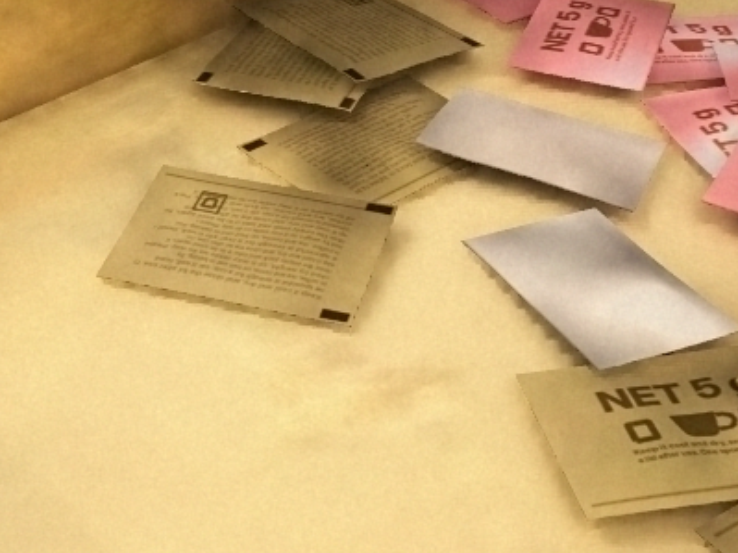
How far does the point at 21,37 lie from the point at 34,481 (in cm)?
14.7

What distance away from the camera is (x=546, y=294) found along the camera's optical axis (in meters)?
0.327

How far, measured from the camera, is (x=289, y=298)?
1.066 feet

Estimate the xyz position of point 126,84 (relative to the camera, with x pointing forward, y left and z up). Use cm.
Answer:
(40.6, 6.9, 5.5)

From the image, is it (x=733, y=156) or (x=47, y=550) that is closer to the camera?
(x=47, y=550)

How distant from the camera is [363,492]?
28.1 centimetres

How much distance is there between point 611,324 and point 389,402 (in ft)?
0.175

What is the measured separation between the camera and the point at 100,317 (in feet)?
1.052

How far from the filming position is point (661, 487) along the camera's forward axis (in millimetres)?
279

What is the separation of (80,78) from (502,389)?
0.165 metres

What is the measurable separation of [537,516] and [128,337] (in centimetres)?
9.9

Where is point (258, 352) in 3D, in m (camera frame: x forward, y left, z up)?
(0.314, 0.024, -0.017)

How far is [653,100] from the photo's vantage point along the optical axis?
1.329 feet

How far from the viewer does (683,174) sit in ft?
1.248

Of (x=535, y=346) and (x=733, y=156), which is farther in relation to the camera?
(x=733, y=156)

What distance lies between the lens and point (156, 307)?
1.065 ft
